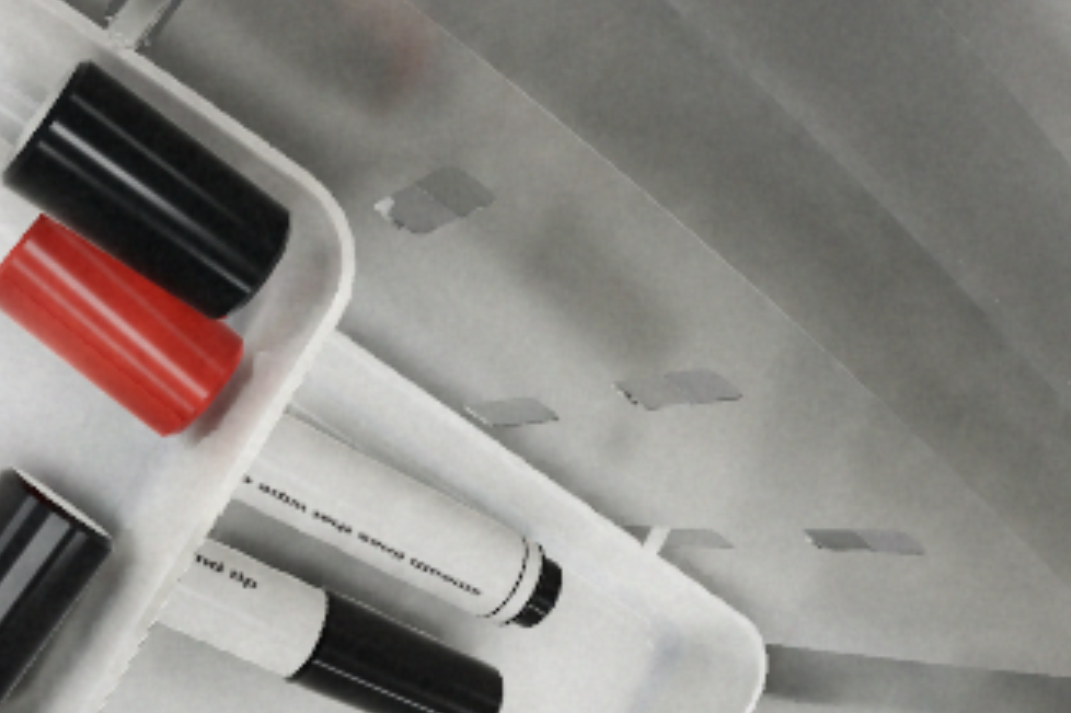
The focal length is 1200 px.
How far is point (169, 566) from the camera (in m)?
0.131
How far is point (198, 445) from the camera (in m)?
0.147
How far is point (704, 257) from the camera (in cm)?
11.7
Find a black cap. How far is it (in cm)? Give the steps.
Location: (70, 165)
Endpoints: (35, 115), (272, 273)
Size in the image = √((272 - 35)² + (273 - 115)²) = 285 px
Physical size ≈ 3.2 cm
Depth = focal length × physical size / size in the image = 1200 × 3.2 / 285 = 13.5 cm
